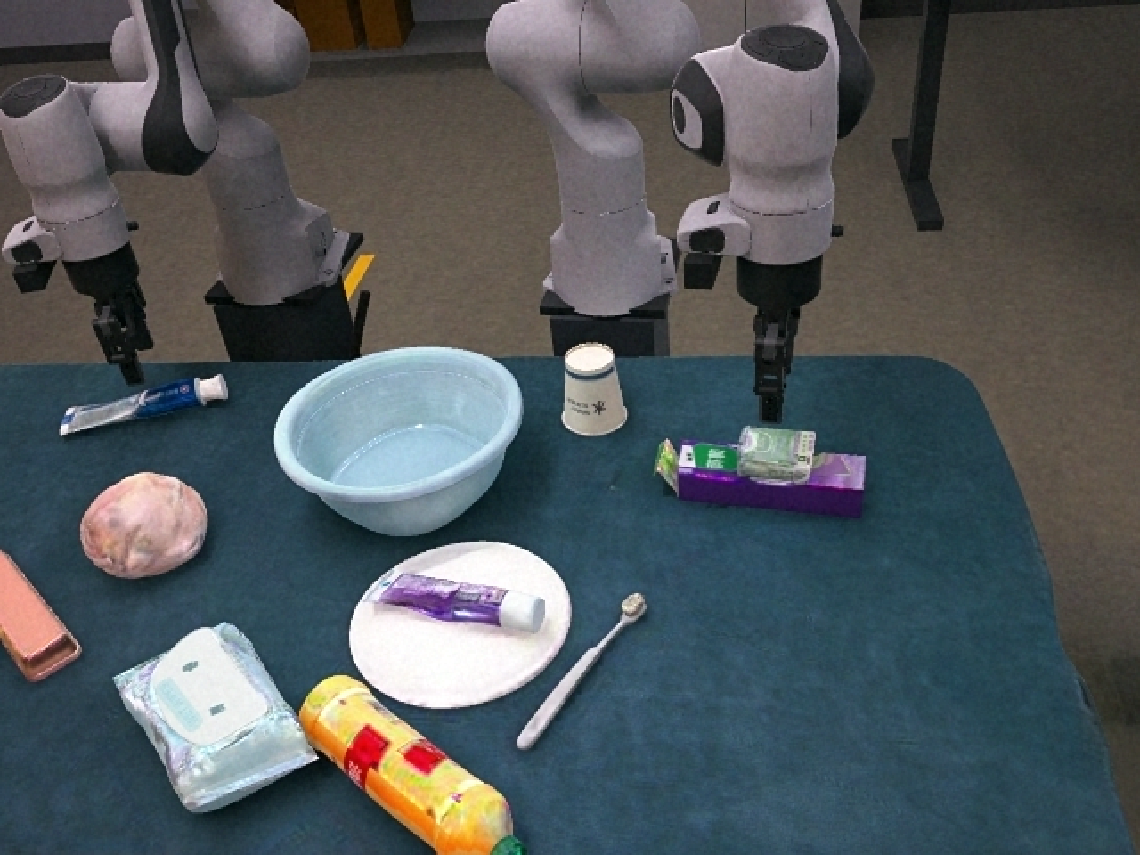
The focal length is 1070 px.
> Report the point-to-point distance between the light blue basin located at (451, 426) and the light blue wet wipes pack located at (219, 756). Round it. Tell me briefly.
Around 20 in.
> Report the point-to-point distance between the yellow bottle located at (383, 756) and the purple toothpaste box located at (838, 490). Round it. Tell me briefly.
Around 20 in.
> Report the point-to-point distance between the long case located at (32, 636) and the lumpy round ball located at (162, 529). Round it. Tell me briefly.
Around 6 in.
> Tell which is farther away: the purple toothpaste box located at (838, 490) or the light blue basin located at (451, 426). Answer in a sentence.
The light blue basin is the farther one.
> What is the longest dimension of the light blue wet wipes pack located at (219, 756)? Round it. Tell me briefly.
Estimated 6 in.
